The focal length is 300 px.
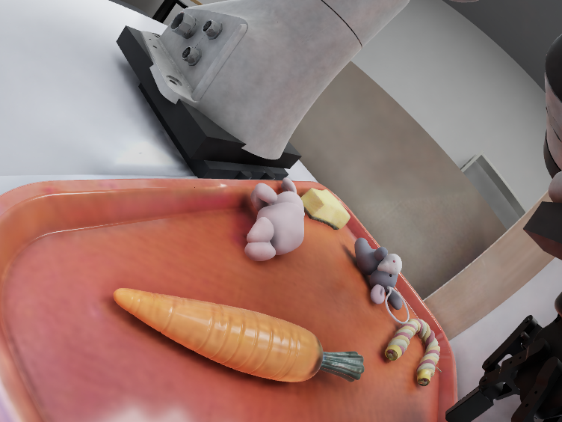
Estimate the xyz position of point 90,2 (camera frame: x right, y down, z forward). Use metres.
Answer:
(-0.327, -0.356, 0.346)

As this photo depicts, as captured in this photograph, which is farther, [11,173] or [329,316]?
[329,316]

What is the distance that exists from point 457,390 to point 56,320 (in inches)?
14.06

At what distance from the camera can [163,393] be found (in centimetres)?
9.4

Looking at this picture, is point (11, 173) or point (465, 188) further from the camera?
point (465, 188)

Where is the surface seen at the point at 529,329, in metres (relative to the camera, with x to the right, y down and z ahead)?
(0.196, 0.094, 0.164)

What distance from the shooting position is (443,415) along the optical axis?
208 mm

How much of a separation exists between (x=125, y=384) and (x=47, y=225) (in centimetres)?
7.3

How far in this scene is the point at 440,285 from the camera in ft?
1.333

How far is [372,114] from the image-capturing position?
0.438m

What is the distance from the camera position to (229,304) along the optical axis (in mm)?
154

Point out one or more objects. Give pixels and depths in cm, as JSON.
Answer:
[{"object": "gray plush toy", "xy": [388, 270], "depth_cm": 29.6}, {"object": "pink plush toy", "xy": [276, 232], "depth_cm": 20.6}, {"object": "yellow sponge", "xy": [323, 200], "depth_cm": 31.9}, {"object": "carrot", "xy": [288, 342], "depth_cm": 12.1}]

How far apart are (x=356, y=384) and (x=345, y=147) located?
0.366 metres

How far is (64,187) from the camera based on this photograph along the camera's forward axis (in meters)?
0.106

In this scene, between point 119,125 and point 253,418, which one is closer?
point 253,418

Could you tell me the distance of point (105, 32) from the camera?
12.14 inches

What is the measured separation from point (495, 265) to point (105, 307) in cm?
43.5

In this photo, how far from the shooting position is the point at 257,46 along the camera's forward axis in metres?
0.210
